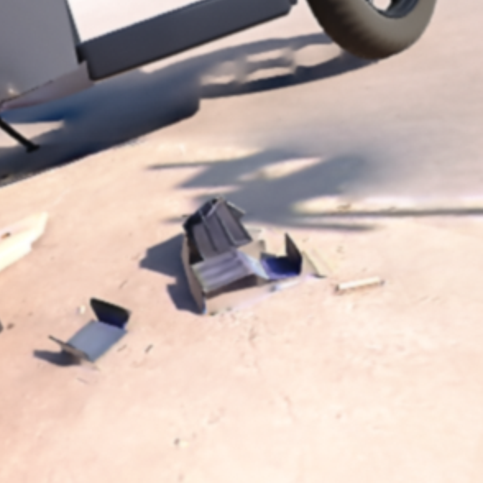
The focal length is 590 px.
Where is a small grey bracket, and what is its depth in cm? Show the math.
Location: (89, 347)
Edges: (69, 351), (119, 307)
Apparent size = √((119 - 69)² + (351 - 307)²) = 67 px
True size ≈ 8.6 cm
Depth = focal length × true size / apparent size = 590 × 8.6 / 67 = 75.7 cm
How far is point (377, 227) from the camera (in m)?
0.787
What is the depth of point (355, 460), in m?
0.511
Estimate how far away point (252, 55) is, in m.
1.597
